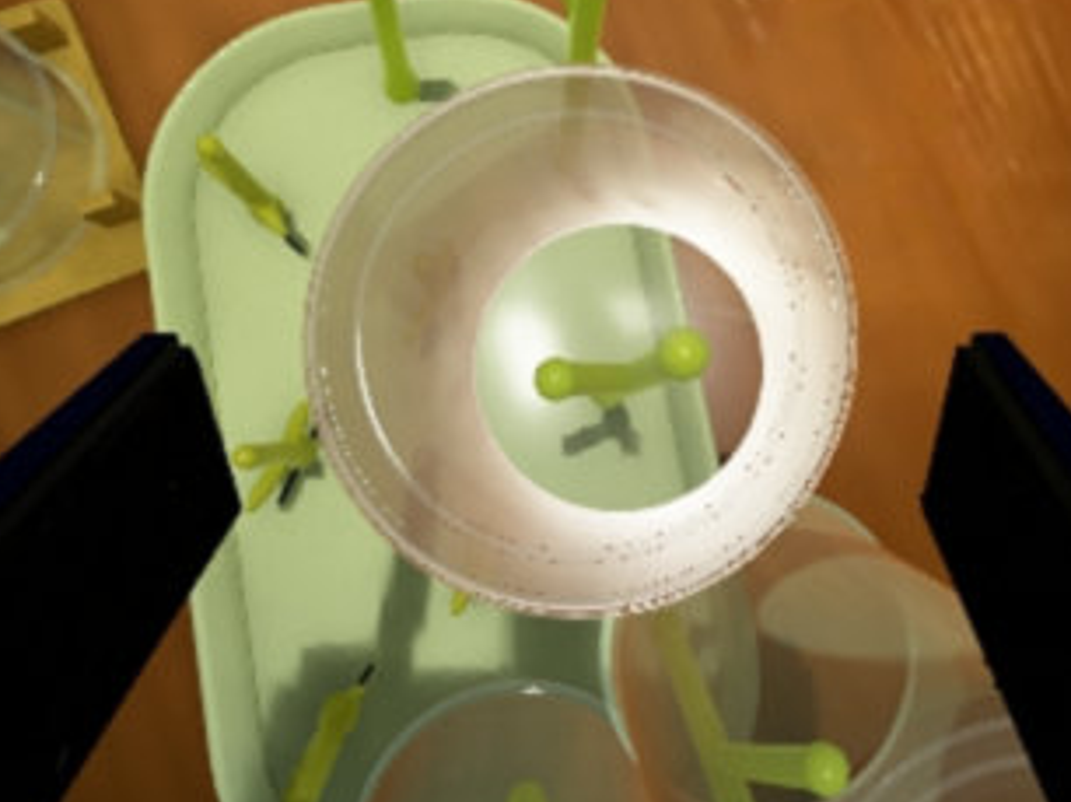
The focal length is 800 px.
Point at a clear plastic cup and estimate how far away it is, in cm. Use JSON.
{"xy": [554, 365], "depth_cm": 10.0}
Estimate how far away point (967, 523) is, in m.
0.087
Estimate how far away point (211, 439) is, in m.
0.094
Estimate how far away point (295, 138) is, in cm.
27.4
